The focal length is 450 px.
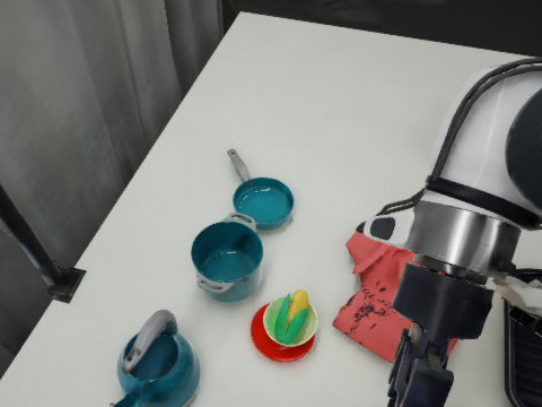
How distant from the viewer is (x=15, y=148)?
700 millimetres

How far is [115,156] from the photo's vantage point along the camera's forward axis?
1.045 meters

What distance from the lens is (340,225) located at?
850mm

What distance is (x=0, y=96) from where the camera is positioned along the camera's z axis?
0.642 metres

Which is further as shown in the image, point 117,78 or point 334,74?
point 334,74

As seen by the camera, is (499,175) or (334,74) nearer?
(499,175)

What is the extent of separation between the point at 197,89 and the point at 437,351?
2.858ft

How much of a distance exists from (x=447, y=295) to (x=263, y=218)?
496 mm

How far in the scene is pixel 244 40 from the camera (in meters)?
1.229

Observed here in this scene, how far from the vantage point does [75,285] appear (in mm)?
749

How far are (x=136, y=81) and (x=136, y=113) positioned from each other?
0.260 ft

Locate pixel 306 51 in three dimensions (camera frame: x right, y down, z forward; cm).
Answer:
(9.2, -39.8, 120.0)

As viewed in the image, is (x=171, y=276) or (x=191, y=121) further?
(x=191, y=121)

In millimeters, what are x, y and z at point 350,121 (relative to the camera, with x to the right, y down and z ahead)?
(177, -183, 1031)

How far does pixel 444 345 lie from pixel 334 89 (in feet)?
2.682

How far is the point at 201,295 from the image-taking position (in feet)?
2.462

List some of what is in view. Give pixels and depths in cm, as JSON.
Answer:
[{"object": "toy corn", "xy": [290, 329], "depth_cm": 66.6}, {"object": "teal pot", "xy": [227, 251], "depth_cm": 80.2}, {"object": "teal frying pan", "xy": [262, 198], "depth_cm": 88.2}, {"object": "teal kettle", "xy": [160, 369], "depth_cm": 67.0}]

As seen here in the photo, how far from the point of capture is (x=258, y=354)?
2.273 feet
